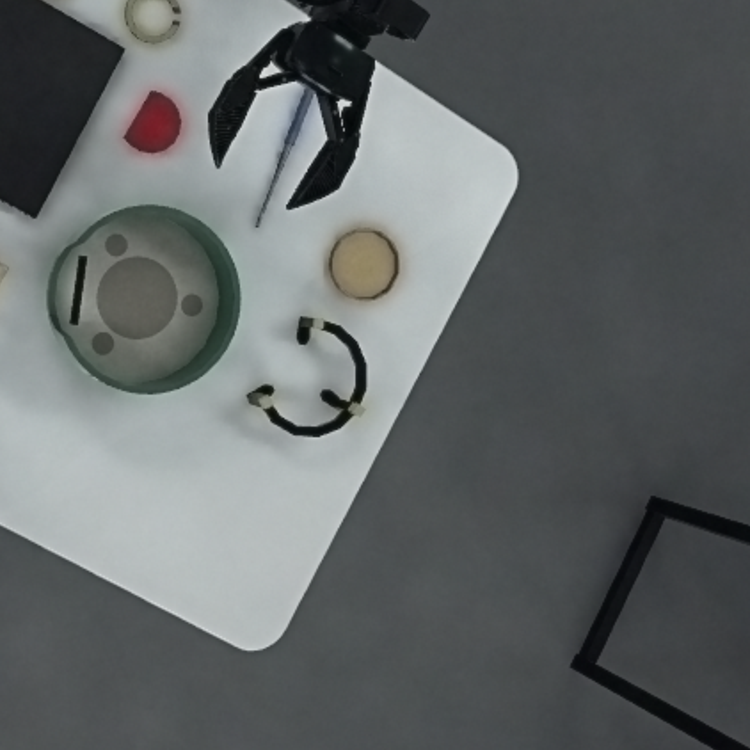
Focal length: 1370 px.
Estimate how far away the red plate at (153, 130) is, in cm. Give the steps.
True span ≈ 6.0 cm
Opposite edges: (142, 150), (172, 100)
Span in the image = √((172 - 142)² + (150 - 100)²) = 58 px
Distance = focal length · true span / span in the image = 1370 · 6.0 / 58 = 141.7 cm
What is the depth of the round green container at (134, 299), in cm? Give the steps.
True span ≈ 18.3 cm
Opposite edges: (57, 254), (230, 341)
Span in the image = √((230 - 57)² + (341 - 254)²) = 194 px
Distance = focal length · true span / span in the image = 1370 · 18.3 / 194 = 129.2 cm
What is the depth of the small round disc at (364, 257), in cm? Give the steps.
True span ≈ 7.6 cm
Opposite edges: (364, 227), (364, 300)
Span in the image = 300 - 227 = 73 px
Distance = focal length · true span / span in the image = 1370 · 7.6 / 73 = 142.6 cm
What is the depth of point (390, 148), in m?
1.447
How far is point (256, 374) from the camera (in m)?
1.406
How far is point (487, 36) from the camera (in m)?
2.349
